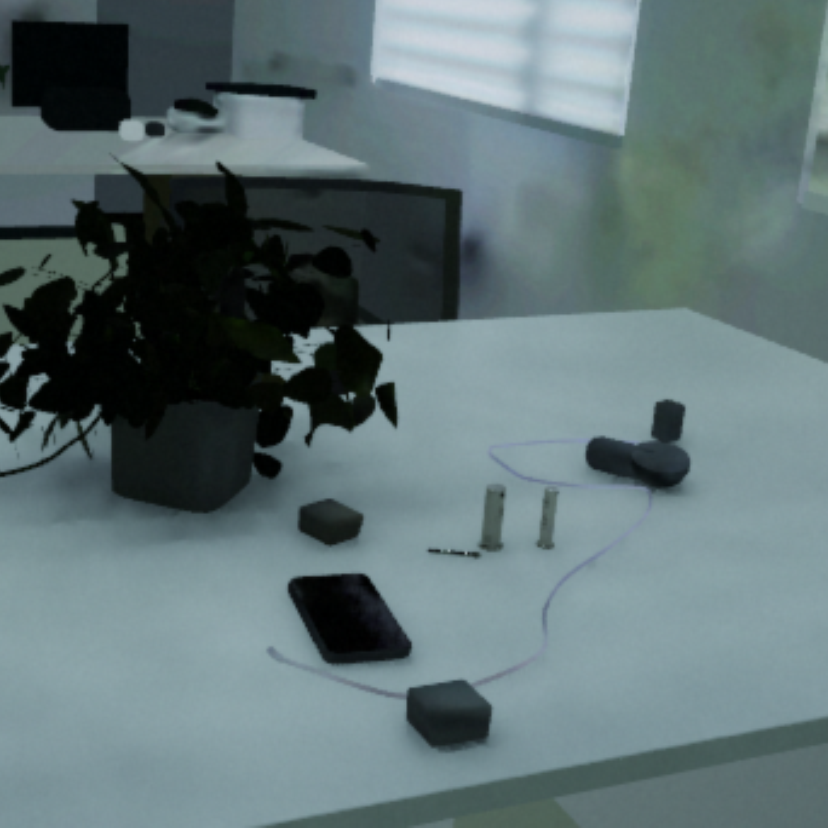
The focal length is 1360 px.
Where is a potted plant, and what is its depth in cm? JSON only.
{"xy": [214, 405], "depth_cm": 138.3}
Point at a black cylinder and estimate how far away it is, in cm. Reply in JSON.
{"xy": [652, 458], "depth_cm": 154.7}
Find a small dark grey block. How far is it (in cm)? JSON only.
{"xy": [451, 708], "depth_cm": 101.7}
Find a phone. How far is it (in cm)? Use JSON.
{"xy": [347, 630], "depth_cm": 116.5}
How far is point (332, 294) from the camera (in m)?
2.23
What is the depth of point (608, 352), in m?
2.11
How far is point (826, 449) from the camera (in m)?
1.72
